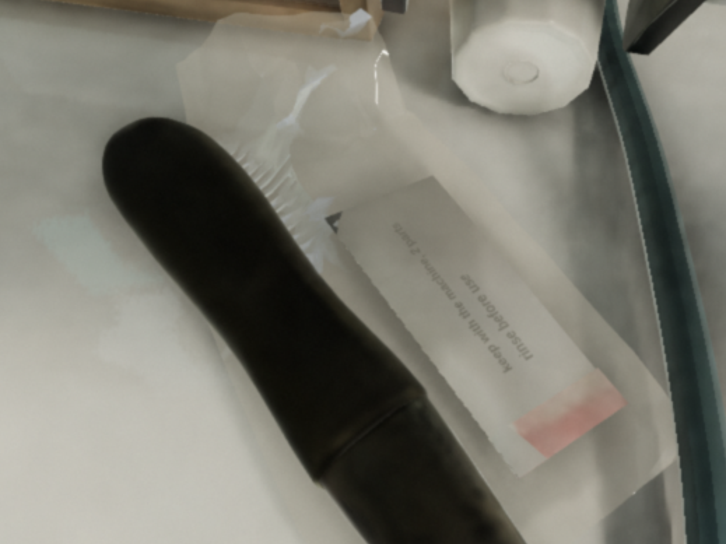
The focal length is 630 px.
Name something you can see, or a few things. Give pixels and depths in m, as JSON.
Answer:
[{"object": "black spoon", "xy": [414, 453], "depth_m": 0.089}, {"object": "dark teal cable", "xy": [711, 490], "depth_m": 0.100}]

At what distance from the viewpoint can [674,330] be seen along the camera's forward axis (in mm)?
116

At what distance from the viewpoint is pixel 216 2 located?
0.200 m

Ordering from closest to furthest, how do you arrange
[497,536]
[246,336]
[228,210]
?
[497,536], [246,336], [228,210]

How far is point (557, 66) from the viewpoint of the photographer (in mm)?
152

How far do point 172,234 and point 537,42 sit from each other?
94 millimetres

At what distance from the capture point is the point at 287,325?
4.14 inches

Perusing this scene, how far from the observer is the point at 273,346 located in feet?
0.339

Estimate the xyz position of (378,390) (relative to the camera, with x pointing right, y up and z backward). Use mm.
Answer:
(2, -18, -94)

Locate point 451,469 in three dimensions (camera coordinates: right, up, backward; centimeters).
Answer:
(1.2, -2.8, -8.8)

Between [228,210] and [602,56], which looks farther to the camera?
[602,56]

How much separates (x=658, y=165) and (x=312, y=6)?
0.375 ft

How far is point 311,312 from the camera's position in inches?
4.17

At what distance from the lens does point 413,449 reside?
9.0 centimetres

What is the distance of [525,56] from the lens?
151 mm

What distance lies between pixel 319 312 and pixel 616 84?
108 mm

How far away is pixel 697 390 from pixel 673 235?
0.034 m

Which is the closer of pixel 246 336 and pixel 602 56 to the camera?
pixel 246 336
